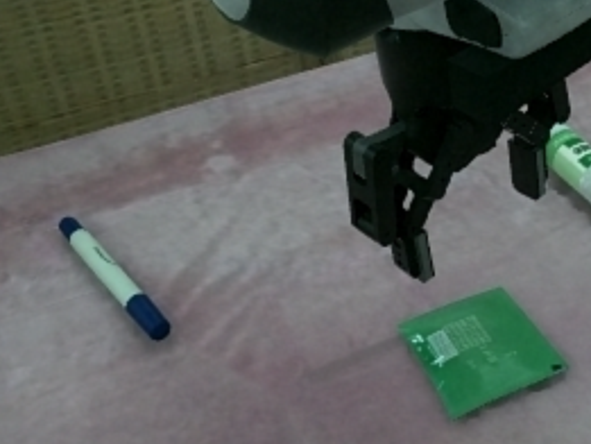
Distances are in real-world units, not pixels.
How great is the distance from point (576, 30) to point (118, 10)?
2.976 ft

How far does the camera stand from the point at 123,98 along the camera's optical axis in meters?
1.300

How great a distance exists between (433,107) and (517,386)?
0.222 metres

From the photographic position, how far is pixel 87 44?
4.081ft

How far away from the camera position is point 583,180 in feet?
2.390

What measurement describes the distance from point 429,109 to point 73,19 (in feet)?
2.768

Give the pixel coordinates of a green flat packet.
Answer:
[474, 359]

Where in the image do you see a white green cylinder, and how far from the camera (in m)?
[569, 164], 0.743 m

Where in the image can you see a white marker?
(82, 248)

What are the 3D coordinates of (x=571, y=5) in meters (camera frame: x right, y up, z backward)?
(0.115, 0.090, -0.386)

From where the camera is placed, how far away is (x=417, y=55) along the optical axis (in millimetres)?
446

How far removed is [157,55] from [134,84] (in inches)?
2.01

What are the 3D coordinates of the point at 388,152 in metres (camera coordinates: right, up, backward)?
(0.046, 0.034, -0.470)

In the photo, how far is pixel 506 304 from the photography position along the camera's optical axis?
669 millimetres

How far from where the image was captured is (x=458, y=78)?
407 mm

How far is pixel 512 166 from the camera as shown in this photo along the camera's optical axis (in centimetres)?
56.9

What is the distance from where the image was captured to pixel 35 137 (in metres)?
1.299
